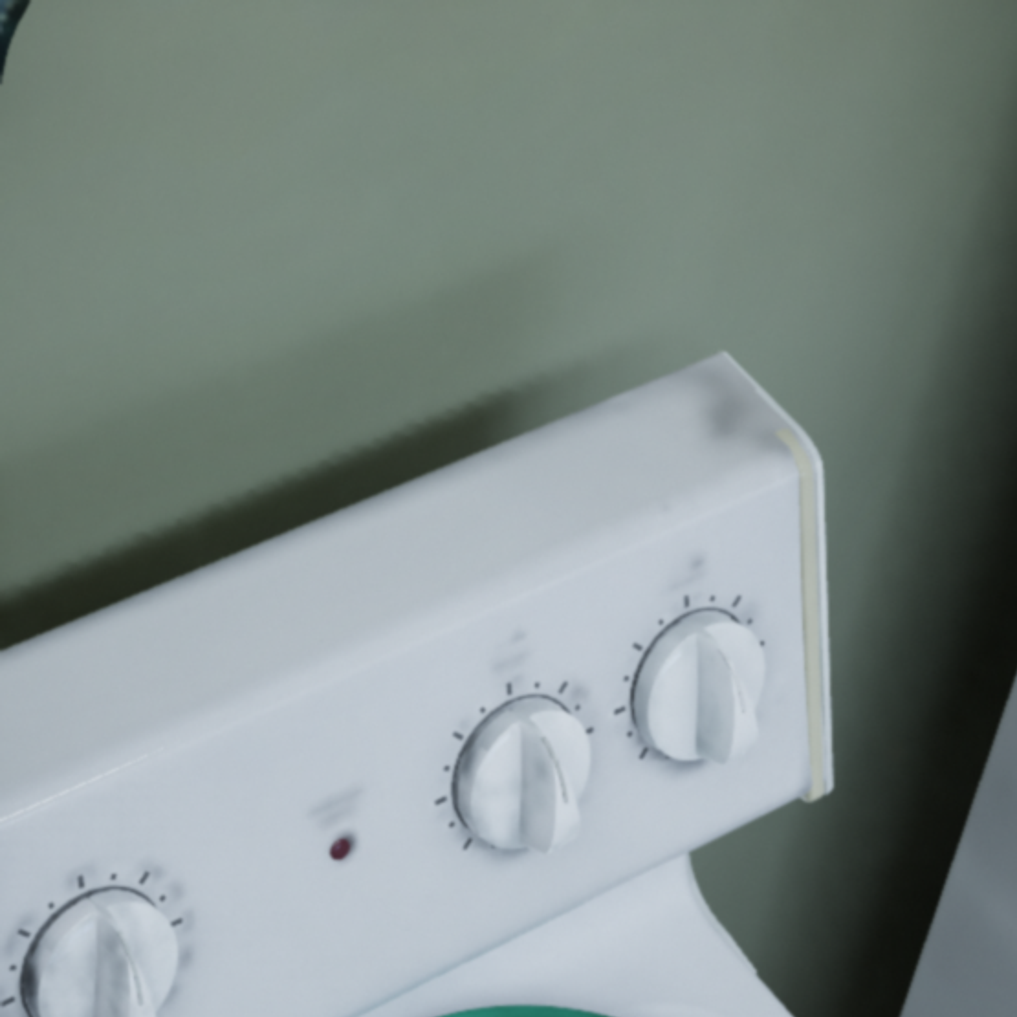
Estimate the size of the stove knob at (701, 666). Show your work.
Physical size ≈ 5.1 cm
Opposite edges: (691, 760), (707, 614)
Size in the image = √((707 − 691)² + (760 − 614)²) = 147 px
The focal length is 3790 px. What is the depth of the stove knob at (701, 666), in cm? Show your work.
Depth = focal length × physical size / size in the image = 3790 × 5.1 / 147 = 131.5 cm
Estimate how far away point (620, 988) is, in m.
1.404
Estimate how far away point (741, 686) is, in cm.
124.6
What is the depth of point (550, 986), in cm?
139.8
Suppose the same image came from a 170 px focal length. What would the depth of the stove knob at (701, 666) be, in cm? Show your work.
Depth = focal length × physical size / size in the image = 170 × 5.1 / 147 = 5.9 cm
